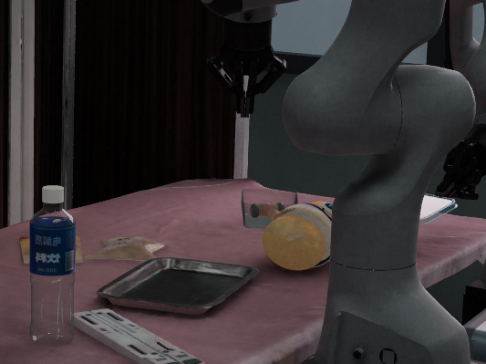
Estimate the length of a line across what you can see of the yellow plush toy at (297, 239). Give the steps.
Actual size ~ 11.1 cm
Edge pixels: (297, 203), (297, 270)
Size in pixels = 270 - 203 = 67 px
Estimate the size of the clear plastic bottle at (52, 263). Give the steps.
Actual size ~ 19.1 cm
Edge pixels: (52, 203), (52, 346)
Size in pixels = 346 - 203 = 143 px
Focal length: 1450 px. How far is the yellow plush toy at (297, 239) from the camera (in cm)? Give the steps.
Distance from the camera = focal length * actual size / size in pixels = 1450 * 11.1 / 67 = 240.2 cm
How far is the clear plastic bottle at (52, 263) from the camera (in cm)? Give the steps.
Distance from the camera = focal length * actual size / size in pixels = 1450 * 19.1 / 143 = 193.7 cm
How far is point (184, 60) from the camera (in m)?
3.11
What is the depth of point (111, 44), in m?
3.04
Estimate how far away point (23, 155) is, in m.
2.71
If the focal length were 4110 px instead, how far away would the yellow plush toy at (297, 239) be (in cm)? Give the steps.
Distance from the camera = focal length * actual size / size in pixels = 4110 * 11.1 / 67 = 680.9 cm
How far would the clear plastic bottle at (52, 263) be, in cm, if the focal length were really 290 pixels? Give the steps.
Distance from the camera = focal length * actual size / size in pixels = 290 * 19.1 / 143 = 38.7 cm
